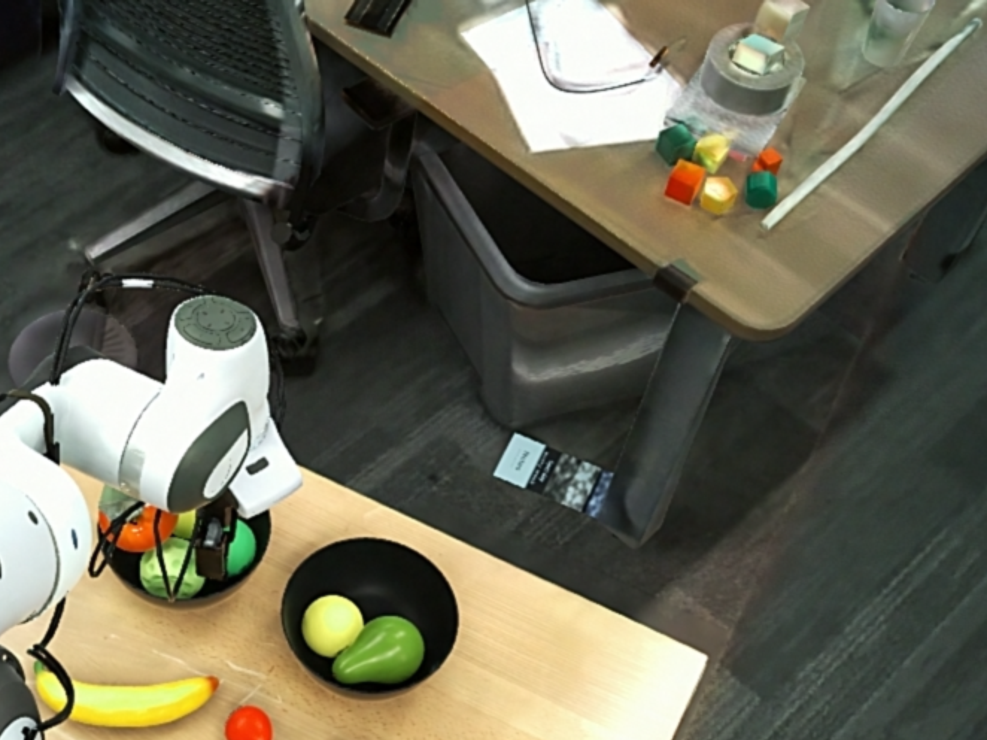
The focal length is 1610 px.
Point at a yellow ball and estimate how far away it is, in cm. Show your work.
Position in the image: (337, 616)
Opposite edges: (309, 645), (352, 602)
Span in the image = sqrt((352 - 309)**2 + (645 - 602)**2) = 61 px
Physical span ~ 5.9 cm
Distance from the camera = focal length * physical span / span in the image = 1610 * 5.9 / 61 = 155.7 cm
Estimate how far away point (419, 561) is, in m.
1.583
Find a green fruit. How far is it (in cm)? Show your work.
Position in the image: (371, 661)
Opposite edges: (346, 649), (424, 649)
Span in the image = 424 - 346 = 78 px
Physical span ~ 7.6 cm
Distance from the camera = focal length * physical span / span in the image = 1610 * 7.6 / 78 = 156.9 cm
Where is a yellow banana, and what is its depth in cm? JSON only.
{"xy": [102, 704], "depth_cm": 150.3}
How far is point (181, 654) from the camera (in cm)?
157.7
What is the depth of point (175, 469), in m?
1.284
